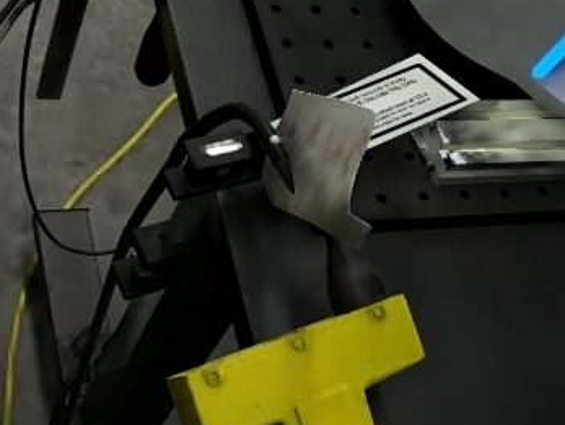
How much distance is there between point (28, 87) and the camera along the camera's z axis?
149.6 cm

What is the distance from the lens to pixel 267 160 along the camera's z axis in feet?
1.60

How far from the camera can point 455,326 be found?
51.5 cm

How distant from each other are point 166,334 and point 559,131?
0.41 m

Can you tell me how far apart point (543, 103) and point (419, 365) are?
0.17 m

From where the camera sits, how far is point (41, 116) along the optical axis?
1.48 m

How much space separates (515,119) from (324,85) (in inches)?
4.10

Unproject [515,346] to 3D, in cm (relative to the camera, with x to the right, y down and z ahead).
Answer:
(11.6, 6.7, 52.1)

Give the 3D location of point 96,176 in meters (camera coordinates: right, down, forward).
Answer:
(-0.263, -0.051, 1.444)

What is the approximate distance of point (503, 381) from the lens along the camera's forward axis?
507 millimetres

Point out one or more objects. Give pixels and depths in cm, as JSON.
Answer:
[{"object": "tag", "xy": [334, 140], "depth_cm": 42.1}, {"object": "power splitter", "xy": [243, 396], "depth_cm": 41.3}]

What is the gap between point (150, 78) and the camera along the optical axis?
2.463 ft

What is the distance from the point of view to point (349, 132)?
410 millimetres

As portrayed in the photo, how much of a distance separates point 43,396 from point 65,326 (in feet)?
0.33

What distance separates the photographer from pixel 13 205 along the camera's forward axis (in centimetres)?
138.5
